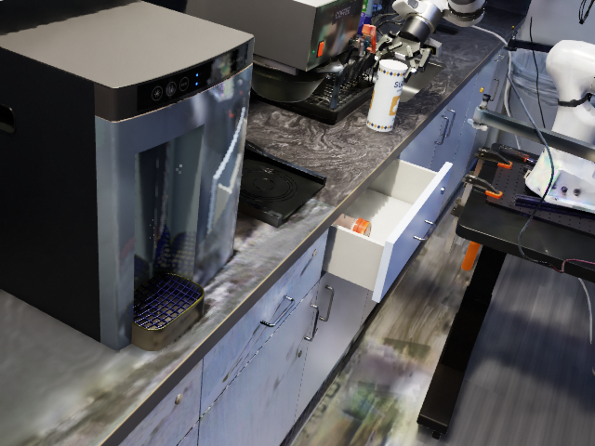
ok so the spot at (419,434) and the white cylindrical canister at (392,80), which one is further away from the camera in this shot That's the spot at (419,434).
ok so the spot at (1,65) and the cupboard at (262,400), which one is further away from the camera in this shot That's the cupboard at (262,400).
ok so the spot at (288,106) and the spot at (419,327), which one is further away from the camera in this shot That's the spot at (419,327).
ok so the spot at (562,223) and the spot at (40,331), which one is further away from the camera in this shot That's the spot at (562,223).
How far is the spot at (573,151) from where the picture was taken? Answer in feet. The spot at (573,151) sits about 3.8 feet away.
